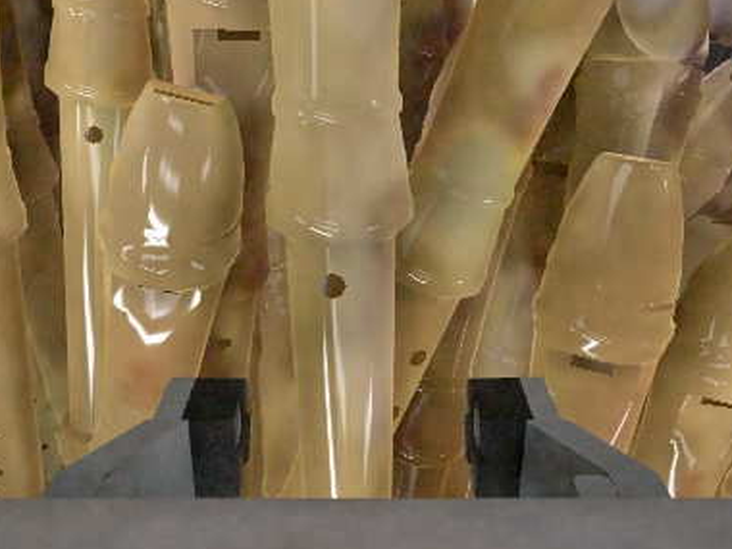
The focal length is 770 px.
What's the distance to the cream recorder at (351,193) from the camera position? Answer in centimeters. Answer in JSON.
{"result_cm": 14.4}
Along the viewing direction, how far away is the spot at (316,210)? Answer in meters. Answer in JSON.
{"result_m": 0.145}
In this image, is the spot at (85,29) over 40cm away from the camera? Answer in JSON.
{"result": false}
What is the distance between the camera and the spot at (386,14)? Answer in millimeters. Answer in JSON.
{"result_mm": 138}
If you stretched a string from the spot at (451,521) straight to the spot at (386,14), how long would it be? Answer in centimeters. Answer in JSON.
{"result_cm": 8.7}
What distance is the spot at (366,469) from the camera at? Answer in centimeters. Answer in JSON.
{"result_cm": 17.1}
